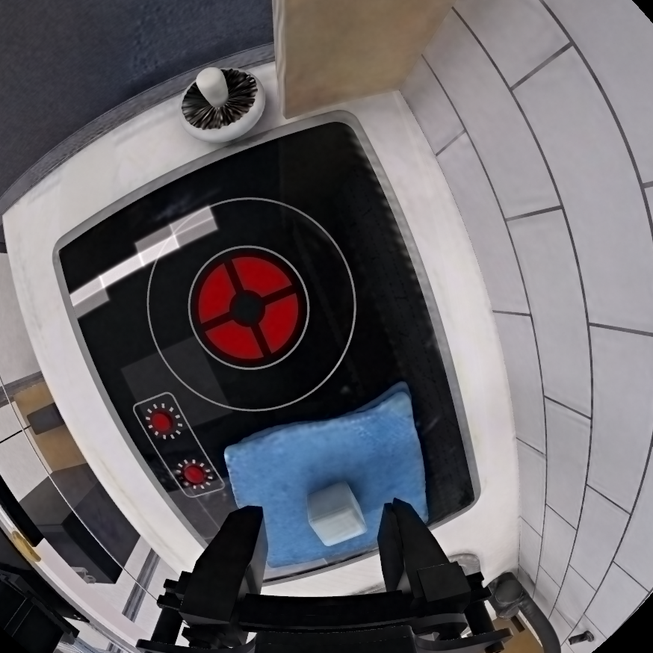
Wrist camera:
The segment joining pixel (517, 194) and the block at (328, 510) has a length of 6.8 inches.
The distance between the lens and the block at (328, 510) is 5.3 inches.
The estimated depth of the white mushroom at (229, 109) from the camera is 4.6 inches.
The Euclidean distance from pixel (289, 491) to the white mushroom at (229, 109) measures 7.9 inches.
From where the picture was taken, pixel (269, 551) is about 6.2 inches away.
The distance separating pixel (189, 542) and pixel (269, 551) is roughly 2.4 inches.
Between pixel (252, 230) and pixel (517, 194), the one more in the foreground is pixel (517, 194).
